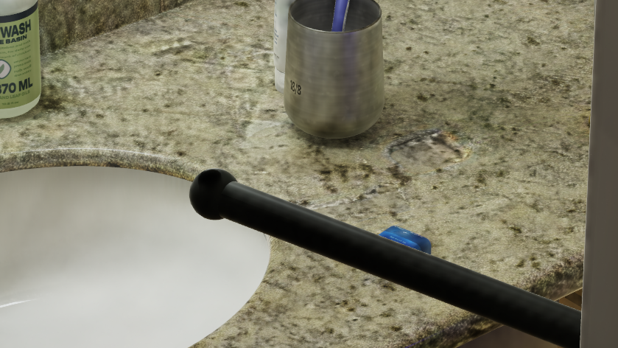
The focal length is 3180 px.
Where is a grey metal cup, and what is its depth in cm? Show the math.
Location: (333, 103)
Endpoints: (285, 64), (382, 64)
Size in the image = 382 - 285 = 97 px
True size ≈ 8.3 cm
Distance from the camera = focal length · true size / size in the image = 3180 · 8.3 / 97 = 272.1 cm
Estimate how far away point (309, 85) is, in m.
2.680
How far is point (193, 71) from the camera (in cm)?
281.8
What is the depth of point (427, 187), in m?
2.652
